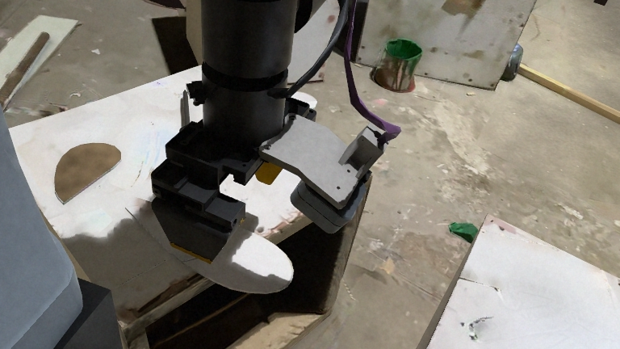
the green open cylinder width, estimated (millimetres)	97
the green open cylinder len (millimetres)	150
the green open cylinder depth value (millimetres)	1251
